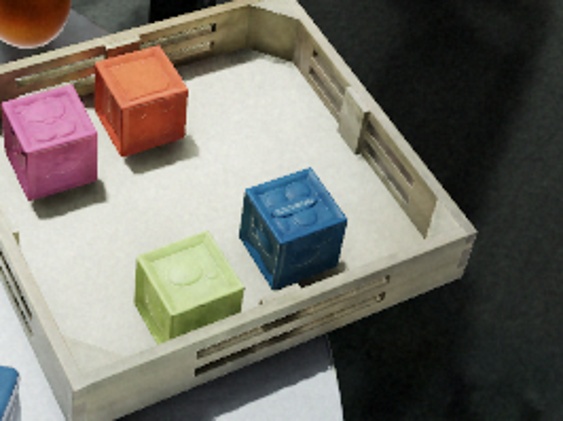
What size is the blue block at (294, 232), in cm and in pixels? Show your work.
Physical size ≈ 7.5 cm
Edge pixels: (274, 180), (312, 276)
Size in the image = √((312 - 274)² + (276 - 180)²) = 103 px
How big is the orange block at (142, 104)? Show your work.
Physical size ≈ 7.4 cm
Edge pixels: (128, 52), (154, 146)
Size in the image = √((154 - 128)² + (146 - 52)²) = 98 px
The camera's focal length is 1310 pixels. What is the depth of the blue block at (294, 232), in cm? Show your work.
Depth = focal length · physical size / size in the image = 1310 · 7.5 / 103 = 95.4 cm
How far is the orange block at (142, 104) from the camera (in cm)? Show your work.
Depth = focal length · physical size / size in the image = 1310 · 7.4 / 98 = 98.9 cm
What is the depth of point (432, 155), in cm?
206.7
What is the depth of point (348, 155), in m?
1.020
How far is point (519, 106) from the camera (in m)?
2.176
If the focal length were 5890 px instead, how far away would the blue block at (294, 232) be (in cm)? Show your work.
Depth = focal length · physical size / size in the image = 5890 · 7.5 / 103 = 428.9 cm
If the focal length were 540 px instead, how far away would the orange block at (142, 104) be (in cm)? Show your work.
Depth = focal length · physical size / size in the image = 540 · 7.4 / 98 = 40.8 cm
